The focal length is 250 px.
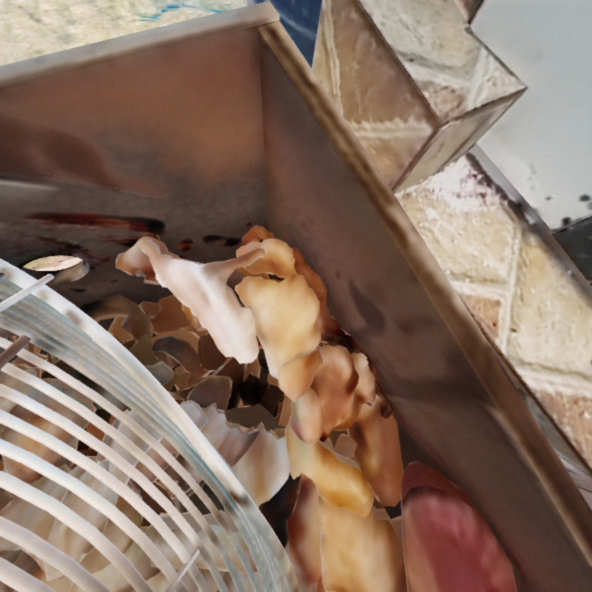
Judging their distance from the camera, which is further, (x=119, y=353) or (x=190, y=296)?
(x=190, y=296)

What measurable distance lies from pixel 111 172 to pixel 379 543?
180 millimetres

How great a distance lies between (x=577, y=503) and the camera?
0.208 ft

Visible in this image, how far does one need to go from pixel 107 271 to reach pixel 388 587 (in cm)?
19.9

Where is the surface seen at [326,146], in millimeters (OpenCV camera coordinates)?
(10, -47, 80)

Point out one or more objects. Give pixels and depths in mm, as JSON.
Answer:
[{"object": "wire skimmer", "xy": [58, 328], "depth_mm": 63}]

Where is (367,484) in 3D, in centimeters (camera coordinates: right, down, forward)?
(3.0, 7.9, 10.7)

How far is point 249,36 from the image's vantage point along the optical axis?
0.08m

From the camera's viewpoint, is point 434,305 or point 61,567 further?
point 434,305

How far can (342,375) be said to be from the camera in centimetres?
12.2

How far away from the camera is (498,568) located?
89mm

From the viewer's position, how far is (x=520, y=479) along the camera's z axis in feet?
0.23

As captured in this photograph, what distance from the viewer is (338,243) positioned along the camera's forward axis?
0.10 metres

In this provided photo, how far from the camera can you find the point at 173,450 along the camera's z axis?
0.336 feet

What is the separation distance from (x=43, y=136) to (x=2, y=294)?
2.14 inches

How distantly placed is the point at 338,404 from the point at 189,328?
0.479 ft

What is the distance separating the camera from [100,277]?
154 mm

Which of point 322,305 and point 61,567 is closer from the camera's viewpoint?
point 61,567
